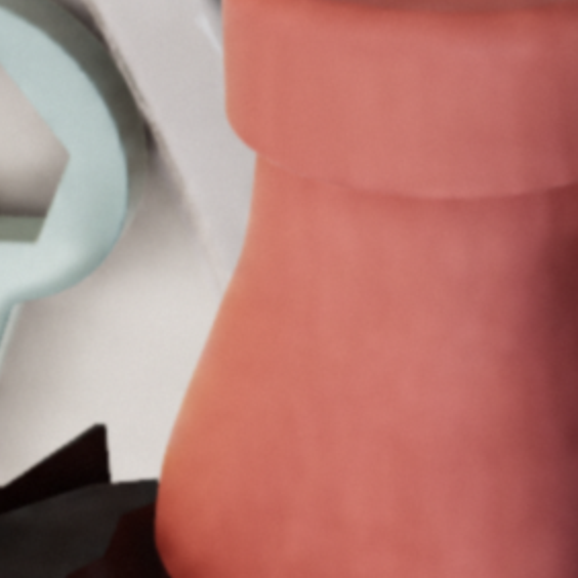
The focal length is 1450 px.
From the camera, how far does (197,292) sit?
0.18m

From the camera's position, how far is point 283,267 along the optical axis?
2.88 inches

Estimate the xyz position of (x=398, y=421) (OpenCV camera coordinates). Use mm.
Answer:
(5, 6, 71)

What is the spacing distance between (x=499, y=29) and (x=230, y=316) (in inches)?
0.92

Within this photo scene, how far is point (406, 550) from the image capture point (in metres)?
0.07

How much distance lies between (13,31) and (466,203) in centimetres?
9.9

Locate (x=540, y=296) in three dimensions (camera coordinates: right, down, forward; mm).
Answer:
(12, 0, 71)

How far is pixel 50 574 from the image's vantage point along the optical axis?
0.07 m

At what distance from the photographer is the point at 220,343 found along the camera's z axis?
0.08 meters

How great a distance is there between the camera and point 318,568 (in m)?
0.07

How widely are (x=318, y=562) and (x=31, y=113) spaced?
110 mm

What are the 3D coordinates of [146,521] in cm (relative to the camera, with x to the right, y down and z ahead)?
(-0.9, 1.4, 8.7)

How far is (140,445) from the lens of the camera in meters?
0.20

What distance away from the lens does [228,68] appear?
7.1 cm

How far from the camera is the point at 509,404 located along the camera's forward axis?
0.07 m
